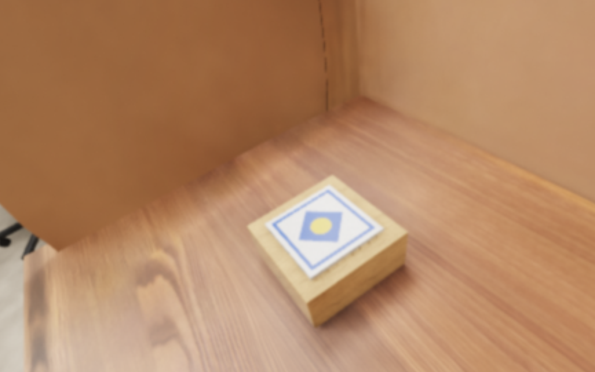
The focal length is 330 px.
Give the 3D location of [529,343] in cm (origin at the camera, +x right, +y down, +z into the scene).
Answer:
(26.8, 18.4, 36.3)

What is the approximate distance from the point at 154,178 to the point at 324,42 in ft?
1.497

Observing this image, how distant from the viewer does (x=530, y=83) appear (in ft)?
1.635

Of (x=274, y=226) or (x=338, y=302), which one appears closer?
(x=338, y=302)

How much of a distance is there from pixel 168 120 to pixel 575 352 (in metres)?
0.695

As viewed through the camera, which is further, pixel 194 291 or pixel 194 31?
pixel 194 31

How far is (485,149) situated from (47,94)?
740mm

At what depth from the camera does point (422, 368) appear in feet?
1.189

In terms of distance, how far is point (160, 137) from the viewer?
0.640m

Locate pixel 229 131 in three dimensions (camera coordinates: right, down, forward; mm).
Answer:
(-148, -112, 715)

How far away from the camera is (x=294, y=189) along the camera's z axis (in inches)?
25.07

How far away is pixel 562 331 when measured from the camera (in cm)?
36.7

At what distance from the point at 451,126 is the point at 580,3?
266mm

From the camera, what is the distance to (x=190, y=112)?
2.133ft

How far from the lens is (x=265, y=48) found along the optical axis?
2.208ft

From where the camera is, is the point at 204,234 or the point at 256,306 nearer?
the point at 256,306

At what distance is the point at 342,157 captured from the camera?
68.1 cm
